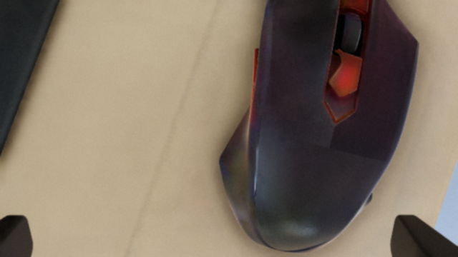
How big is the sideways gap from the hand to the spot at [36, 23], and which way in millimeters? left 76
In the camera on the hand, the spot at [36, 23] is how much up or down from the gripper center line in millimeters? up 19
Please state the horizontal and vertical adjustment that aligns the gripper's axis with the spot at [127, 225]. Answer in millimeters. left 41, down 65
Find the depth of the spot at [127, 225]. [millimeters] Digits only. 221
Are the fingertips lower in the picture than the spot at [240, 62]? Yes.
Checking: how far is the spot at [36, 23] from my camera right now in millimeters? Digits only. 207
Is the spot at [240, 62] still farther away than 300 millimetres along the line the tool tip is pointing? No.
